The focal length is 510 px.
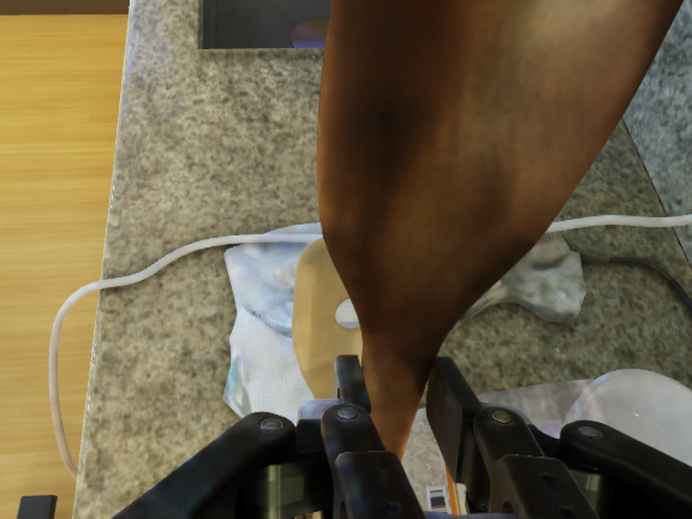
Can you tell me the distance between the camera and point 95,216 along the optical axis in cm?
146.5

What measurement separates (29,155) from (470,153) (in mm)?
1782

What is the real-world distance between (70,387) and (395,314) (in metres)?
1.343

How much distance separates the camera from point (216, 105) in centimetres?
59.2

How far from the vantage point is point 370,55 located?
0.322 ft

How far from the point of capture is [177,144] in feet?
1.834

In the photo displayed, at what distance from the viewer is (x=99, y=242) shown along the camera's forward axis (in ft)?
4.688

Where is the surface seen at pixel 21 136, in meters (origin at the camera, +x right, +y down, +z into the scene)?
(-1.051, -0.399, 1.563)

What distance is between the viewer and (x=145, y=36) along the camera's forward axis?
0.630 metres

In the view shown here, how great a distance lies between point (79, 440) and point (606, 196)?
122.2 cm

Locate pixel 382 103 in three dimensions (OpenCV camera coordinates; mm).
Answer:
(7, -32, 104)

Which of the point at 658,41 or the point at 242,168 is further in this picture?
the point at 242,168

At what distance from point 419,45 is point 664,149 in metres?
0.605

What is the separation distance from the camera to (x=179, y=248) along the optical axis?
1.645 ft

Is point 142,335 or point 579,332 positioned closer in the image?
point 142,335

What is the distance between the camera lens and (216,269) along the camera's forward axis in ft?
1.626

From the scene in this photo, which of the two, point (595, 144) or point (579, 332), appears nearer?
point (595, 144)

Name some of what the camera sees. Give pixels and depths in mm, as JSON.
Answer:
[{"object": "white power cord", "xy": [178, 252], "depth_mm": 485}]
